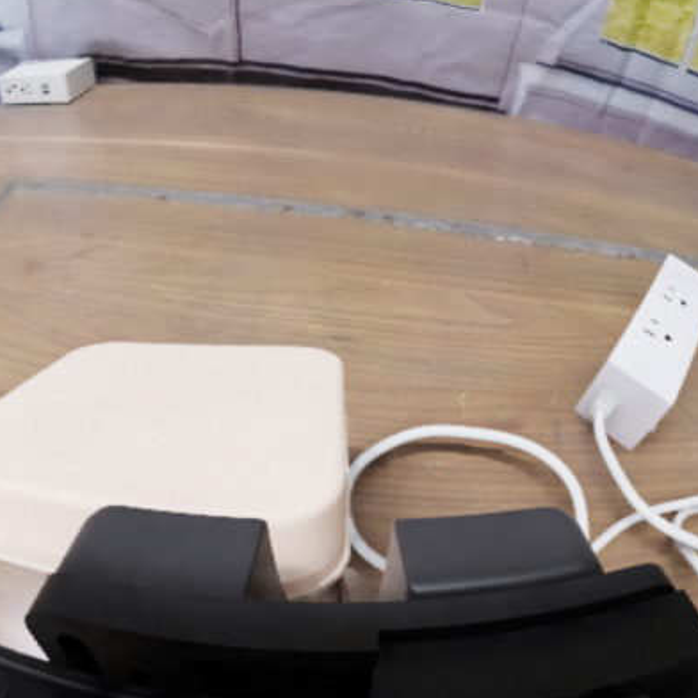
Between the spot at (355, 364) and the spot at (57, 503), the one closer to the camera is the spot at (57, 503).
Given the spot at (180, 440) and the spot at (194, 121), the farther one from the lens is the spot at (194, 121).
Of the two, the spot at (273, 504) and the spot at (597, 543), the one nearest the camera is the spot at (273, 504).
